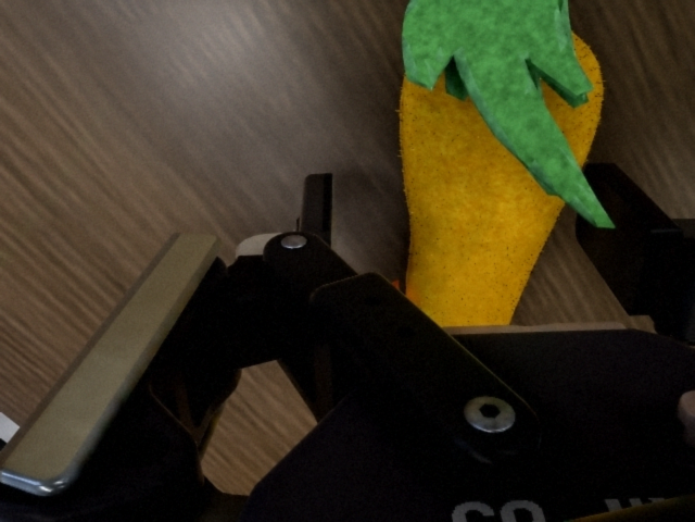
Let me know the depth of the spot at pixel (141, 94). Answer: Approx. 6.5 in
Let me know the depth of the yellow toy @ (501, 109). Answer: Approx. 4.0 in
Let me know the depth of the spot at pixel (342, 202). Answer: Approx. 7.1 in
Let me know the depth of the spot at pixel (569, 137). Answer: Approx. 5.3 in
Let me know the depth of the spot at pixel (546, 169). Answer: Approx. 3.9 in
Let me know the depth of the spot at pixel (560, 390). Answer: Approx. 3.4 in
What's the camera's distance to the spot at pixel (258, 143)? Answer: Approx. 6.7 in
